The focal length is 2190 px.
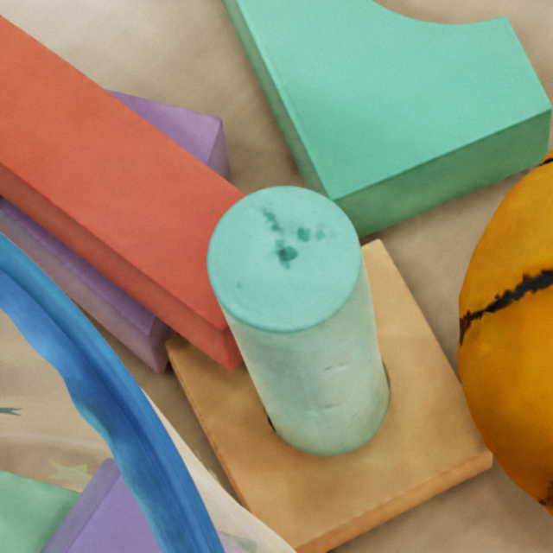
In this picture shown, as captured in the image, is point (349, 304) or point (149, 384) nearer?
point (349, 304)

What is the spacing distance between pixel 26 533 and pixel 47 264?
0.135 m

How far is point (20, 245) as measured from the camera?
2.276 ft

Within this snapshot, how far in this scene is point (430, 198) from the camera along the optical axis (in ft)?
2.273

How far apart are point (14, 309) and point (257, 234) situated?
16.0 centimetres

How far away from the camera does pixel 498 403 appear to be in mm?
600

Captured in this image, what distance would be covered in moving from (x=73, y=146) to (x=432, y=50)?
0.393ft

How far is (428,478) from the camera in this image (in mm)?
647

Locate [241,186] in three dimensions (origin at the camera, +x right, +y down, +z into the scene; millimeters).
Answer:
(-11, -29, 709)

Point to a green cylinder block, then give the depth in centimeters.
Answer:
(333, 389), 58.1 centimeters

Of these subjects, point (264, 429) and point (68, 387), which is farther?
point (264, 429)

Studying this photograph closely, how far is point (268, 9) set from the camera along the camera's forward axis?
688 mm

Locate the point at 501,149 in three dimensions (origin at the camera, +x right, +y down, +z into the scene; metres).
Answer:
(0.070, -0.040, 0.682)

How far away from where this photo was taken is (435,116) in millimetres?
671

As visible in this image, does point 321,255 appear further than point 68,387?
Yes

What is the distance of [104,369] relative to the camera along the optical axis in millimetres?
374

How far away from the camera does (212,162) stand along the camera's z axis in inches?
26.64

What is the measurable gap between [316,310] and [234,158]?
0.193m
